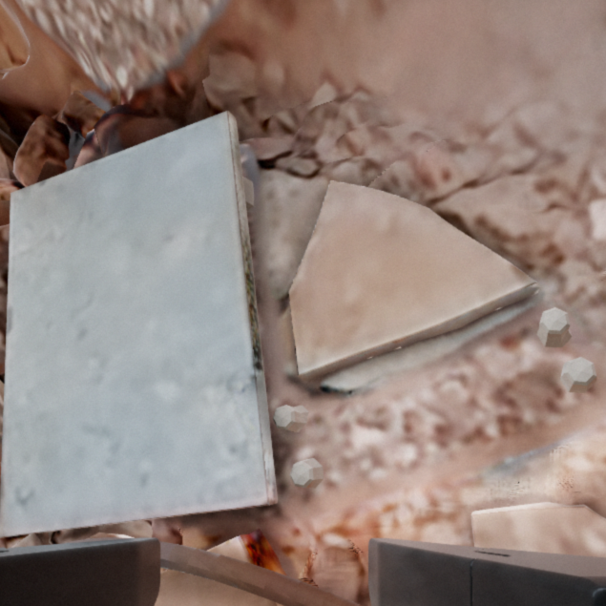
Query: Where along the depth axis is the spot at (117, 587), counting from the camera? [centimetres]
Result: 8.4 cm.
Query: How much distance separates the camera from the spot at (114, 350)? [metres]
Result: 0.180 m.
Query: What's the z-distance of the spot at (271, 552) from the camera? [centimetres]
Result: 16.2 cm.
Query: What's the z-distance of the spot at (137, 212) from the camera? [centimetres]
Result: 19.0 cm.
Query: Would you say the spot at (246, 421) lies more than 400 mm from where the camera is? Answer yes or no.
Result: No.
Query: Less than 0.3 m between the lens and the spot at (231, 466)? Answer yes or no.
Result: Yes.
